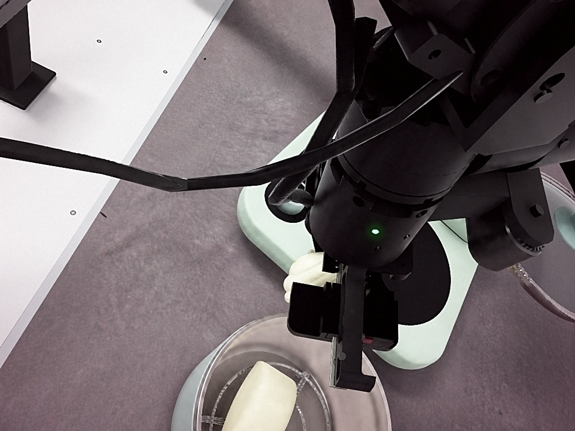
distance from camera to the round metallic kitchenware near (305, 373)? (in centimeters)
approximately 39.1 cm
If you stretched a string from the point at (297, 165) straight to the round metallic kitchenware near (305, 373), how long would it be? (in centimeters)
approximately 31.2 cm
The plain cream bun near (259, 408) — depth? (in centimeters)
approximately 31.8 cm
